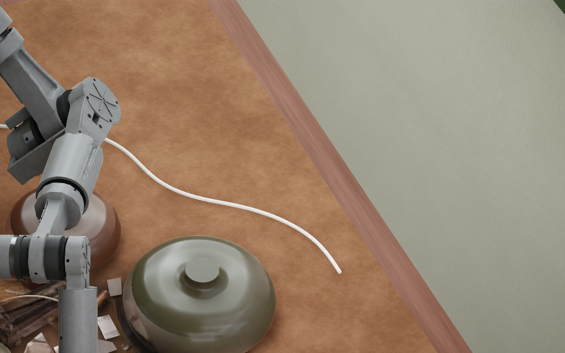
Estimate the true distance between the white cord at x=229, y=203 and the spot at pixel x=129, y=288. approx. 0.21 meters
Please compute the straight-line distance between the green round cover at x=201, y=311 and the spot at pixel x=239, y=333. approx. 0.05 meters
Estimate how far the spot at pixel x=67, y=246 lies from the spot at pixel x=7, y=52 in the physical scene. approx. 0.32 meters
